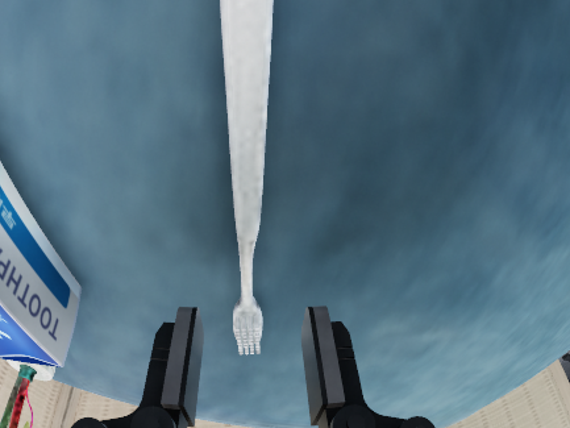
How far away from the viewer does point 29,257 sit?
10.7 cm

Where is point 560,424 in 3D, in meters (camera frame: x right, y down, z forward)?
(0.679, 0.488, 0.519)

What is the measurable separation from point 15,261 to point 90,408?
66.6 centimetres

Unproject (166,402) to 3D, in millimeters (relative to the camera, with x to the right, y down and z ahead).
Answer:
(-32, 52, 80)

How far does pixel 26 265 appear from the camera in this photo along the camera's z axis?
0.343ft

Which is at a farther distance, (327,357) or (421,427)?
(327,357)

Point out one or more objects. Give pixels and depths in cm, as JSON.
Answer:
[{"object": "white toothbrush", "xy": [238, 23], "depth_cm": 7.9}]

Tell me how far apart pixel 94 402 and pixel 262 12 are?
2.510ft

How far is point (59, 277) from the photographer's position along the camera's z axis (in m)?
0.126

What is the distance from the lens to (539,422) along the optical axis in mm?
562

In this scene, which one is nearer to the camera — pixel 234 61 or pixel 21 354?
pixel 234 61

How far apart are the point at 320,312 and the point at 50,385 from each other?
2.413 feet

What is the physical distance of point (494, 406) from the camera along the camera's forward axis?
2.203 ft

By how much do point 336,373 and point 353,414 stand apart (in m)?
0.014

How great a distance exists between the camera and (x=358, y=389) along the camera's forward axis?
92mm

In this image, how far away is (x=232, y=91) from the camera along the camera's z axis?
0.299 ft

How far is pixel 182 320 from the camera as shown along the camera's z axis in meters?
0.103
